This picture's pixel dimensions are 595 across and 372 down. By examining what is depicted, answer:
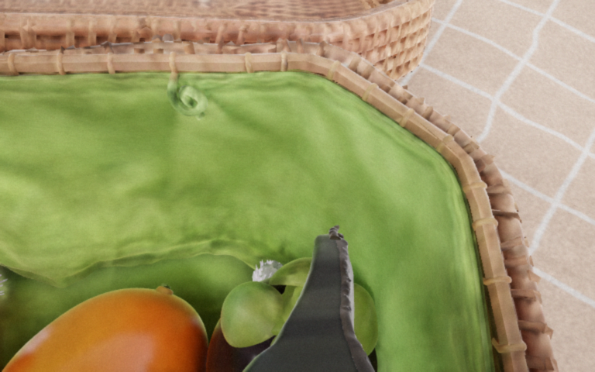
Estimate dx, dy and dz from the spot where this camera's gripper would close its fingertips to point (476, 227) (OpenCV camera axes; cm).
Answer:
(0.0, -0.7, 1.2)

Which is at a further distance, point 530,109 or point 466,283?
point 530,109

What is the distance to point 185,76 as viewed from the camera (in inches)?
6.22

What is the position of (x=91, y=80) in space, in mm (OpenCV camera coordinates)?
(-54, -27, 158)

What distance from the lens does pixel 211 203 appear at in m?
0.223

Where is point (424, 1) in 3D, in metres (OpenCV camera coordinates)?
(0.048, -0.070, 0.229)

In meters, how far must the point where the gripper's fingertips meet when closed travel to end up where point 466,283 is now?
0.011

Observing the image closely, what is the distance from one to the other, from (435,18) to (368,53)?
0.150 meters

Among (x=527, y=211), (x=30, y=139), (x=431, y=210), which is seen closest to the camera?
(x=431, y=210)

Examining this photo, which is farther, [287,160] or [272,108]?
[287,160]

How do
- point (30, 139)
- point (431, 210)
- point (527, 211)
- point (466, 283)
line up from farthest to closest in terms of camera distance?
point (527, 211), point (30, 139), point (431, 210), point (466, 283)

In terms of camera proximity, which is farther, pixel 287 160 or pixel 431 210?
pixel 287 160

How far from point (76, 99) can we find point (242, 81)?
1.81 inches

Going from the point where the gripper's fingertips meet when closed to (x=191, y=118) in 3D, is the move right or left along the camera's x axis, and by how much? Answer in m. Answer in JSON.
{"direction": "left", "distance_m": 0.070}

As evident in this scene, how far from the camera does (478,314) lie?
0.417ft

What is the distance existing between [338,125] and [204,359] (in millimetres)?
94

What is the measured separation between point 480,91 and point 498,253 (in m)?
0.205

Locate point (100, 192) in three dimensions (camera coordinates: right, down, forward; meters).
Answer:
(-0.068, 0.002, 0.209)

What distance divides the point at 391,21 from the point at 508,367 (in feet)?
0.432

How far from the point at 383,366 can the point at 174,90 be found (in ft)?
0.346

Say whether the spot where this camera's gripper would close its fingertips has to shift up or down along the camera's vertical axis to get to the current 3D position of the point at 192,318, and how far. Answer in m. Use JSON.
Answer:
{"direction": "down", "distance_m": 0.028}

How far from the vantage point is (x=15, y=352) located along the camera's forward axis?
0.768 feet

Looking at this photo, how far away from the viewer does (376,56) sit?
8.47 inches

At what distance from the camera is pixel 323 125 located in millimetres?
173

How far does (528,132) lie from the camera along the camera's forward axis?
1.001 feet

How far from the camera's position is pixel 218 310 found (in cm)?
23.8

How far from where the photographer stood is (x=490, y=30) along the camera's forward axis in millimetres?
340
